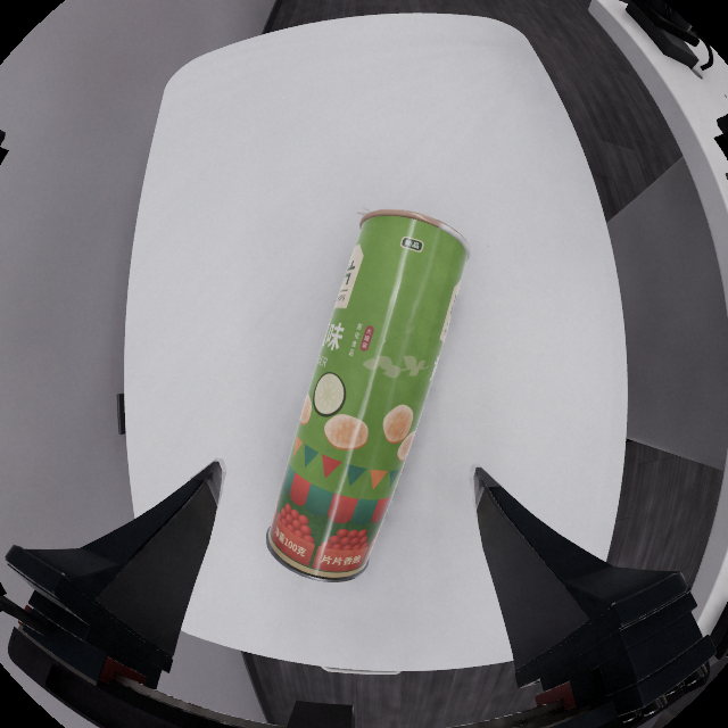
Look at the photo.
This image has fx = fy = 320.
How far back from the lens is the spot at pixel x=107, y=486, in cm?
48.1

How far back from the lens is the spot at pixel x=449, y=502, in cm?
21.0

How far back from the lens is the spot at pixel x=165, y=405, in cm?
23.5

